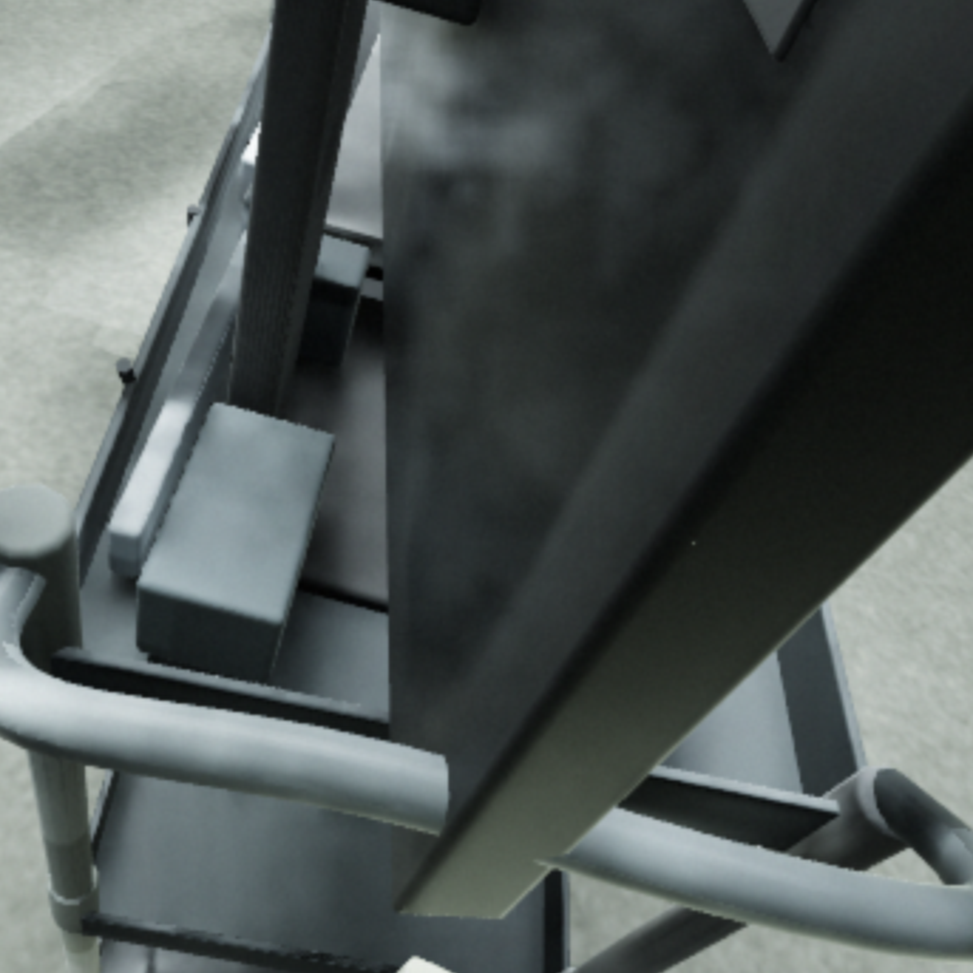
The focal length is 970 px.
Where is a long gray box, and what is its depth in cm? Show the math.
Pixel: (231, 537)
Endpoints: (193, 665), (265, 417)
Apparent size = √((265 - 193)² + (665 - 417)²) = 258 px
Physical size ≈ 11.5 cm
Depth = focal length × physical size / apparent size = 970 × 11.5 / 258 = 43.2 cm
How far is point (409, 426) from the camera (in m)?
0.363
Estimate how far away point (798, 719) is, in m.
0.468
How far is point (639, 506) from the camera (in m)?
0.158
